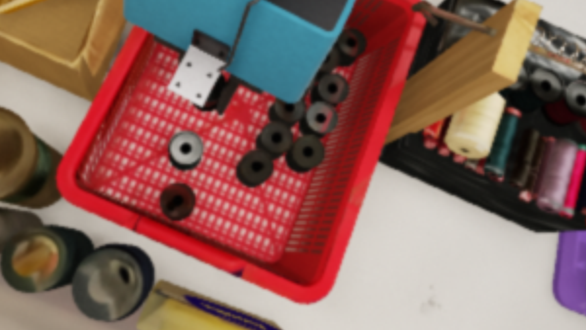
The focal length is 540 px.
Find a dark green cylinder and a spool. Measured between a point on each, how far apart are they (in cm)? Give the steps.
Dark green cylinder: pixel (63, 254), depth ≈ 36.2 cm
Spool: pixel (352, 38), depth ≈ 52.3 cm
Gap in the image plane ≈ 27.1 cm
Depth gap = 52.3 - 36.2 = 16.1 cm
Straight-line distance = √(gap in the image plane² + depth gap²) = √(27.1² + 16.1²) = 31.5 cm
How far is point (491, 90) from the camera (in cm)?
34.1
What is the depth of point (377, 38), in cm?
52.6
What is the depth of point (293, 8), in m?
0.320
